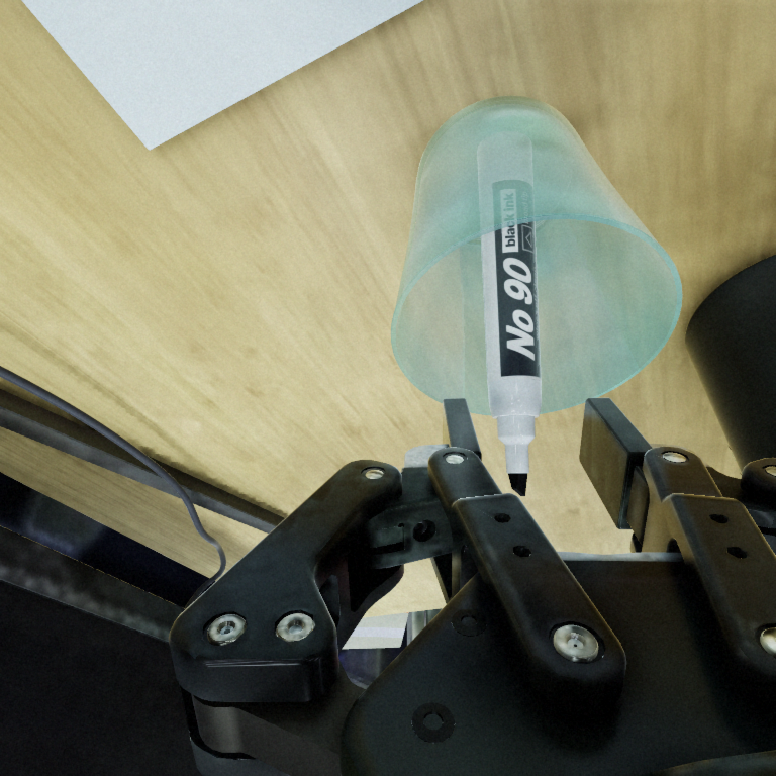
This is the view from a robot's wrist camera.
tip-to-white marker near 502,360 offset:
Left 0.7 centimeters, up 1.9 centimeters, forward 0.6 centimeters
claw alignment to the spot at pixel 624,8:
Right 2.6 centimeters, up 11.8 centimeters
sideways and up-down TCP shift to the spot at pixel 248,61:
Left 8.7 centimeters, up 10.5 centimeters
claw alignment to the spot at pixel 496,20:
Left 1.1 centimeters, up 11.5 centimeters
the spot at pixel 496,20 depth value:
16.4 centimeters
